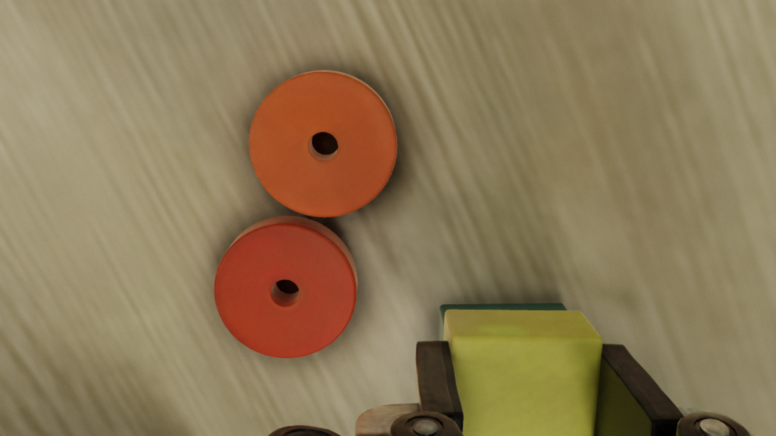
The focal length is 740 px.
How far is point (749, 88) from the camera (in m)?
0.19
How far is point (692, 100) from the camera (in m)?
0.19
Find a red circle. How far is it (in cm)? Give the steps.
Location: (306, 256)
Edges: (285, 215), (285, 358)
Span in the image = 358 - 215 = 143 px
True span ~ 3.7 cm
Depth = focal length * true span / span in the image = 740 * 3.7 / 143 = 19.1 cm
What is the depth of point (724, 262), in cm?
20.1
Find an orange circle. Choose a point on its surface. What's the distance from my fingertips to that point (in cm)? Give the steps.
Where the fingertips would meet: at (515, 382), depth ~ 16.8 cm
Orange circle: at (275, 168), depth ~ 18.2 cm
Forward = object depth - fingertip depth = 18.2 - 16.8 = 1.4 cm
Right of the fingertips ~ -5.6 cm
Down from the fingertips ~ -4.9 cm
Distance = sqrt(forward**2 + right**2 + down**2) = sqrt(1.4**2 + (-5.6)**2 + (-4.9)**2) = 7.6 cm
